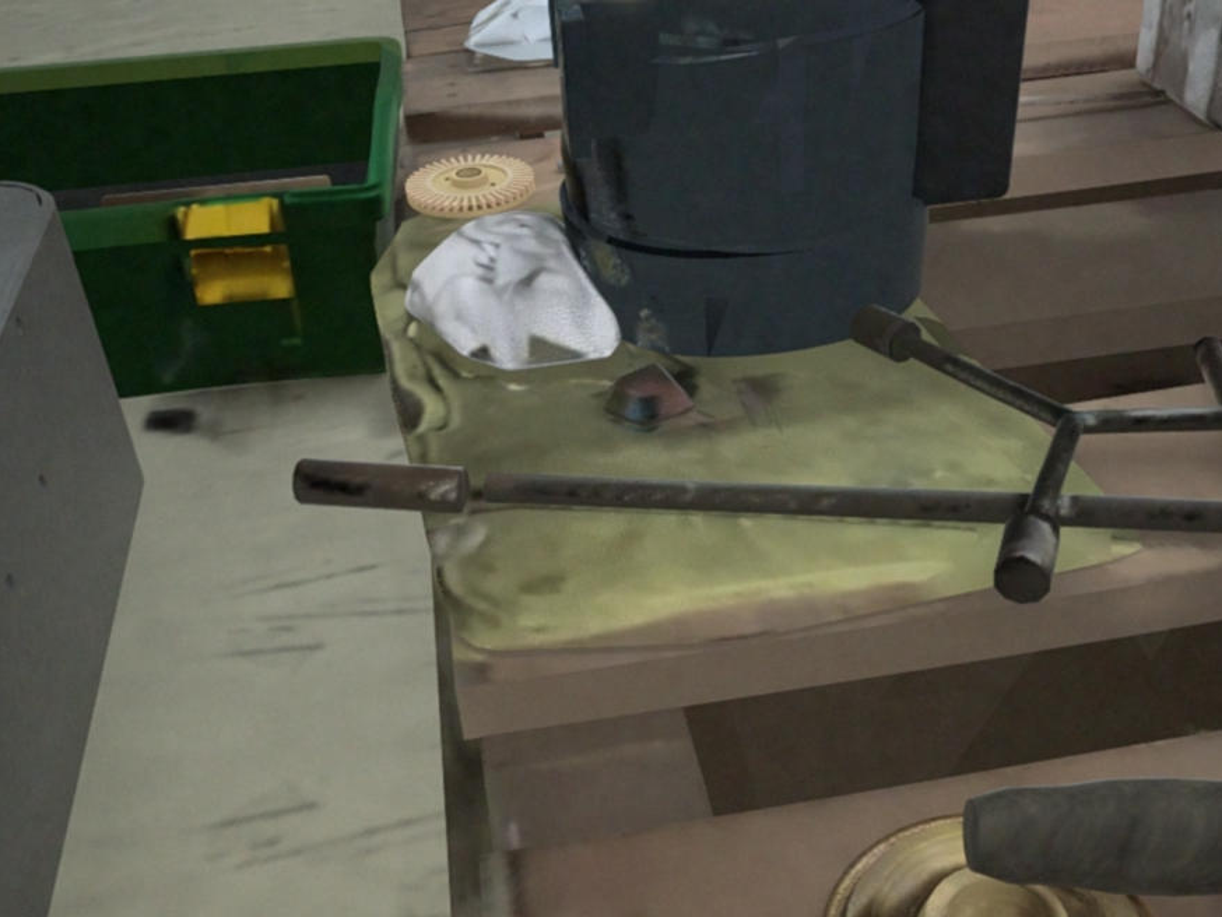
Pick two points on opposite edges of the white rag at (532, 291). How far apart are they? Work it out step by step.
Physical span ≈ 5.8 cm
Endpoints: (446, 340), (580, 265)
Apparent span = √((580 - 446)² + (340 - 265)²) = 154 px
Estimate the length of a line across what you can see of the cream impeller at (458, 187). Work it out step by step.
Physical span ≈ 5.9 cm
Endpoints: (407, 193), (533, 179)
Apparent span = √((533 - 407)² + (193 - 179)²) = 127 px
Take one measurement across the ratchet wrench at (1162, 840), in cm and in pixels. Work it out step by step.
Physical span ≈ 2.5 cm
Endpoints: (1162, 777), (1162, 896)
Apparent span = 896 - 777 = 119 px
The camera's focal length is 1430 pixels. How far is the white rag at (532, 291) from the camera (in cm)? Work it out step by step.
Depth = focal length × physical span / apparent span = 1430 × 5.8 / 154 = 53.9 cm
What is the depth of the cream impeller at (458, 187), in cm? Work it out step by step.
Depth = focal length × physical span / apparent span = 1430 × 5.9 / 127 = 66.4 cm
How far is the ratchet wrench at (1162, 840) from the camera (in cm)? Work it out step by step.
Depth = focal length × physical span / apparent span = 1430 × 2.5 / 119 = 30.0 cm
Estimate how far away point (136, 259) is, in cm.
101.1
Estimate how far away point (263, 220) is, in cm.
99.1
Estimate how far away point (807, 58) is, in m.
0.47
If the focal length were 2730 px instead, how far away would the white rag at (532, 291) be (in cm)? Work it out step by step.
Depth = focal length × physical span / apparent span = 2730 × 5.8 / 154 = 102.8 cm
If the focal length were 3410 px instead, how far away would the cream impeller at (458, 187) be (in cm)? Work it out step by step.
Depth = focal length × physical span / apparent span = 3410 × 5.9 / 127 = 158.4 cm
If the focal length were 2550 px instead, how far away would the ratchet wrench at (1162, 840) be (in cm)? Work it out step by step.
Depth = focal length × physical span / apparent span = 2550 × 2.5 / 119 = 53.6 cm
